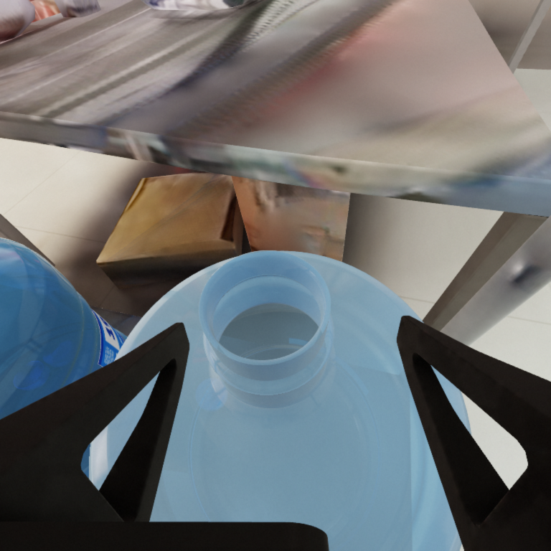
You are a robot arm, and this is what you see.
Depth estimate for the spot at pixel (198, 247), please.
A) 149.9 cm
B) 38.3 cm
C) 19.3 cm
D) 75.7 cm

D

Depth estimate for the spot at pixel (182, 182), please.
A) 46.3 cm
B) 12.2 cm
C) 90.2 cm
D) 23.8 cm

C

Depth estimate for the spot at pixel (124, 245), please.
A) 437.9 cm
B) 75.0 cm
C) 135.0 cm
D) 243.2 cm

B

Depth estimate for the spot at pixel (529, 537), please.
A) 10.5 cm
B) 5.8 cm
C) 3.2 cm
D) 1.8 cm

B

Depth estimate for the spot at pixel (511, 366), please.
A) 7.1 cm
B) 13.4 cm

A

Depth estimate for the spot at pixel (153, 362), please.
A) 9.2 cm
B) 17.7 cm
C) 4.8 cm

A

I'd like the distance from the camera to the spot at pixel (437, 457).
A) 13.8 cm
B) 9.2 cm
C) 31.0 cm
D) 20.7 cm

B

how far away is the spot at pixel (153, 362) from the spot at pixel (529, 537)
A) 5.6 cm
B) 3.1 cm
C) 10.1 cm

C

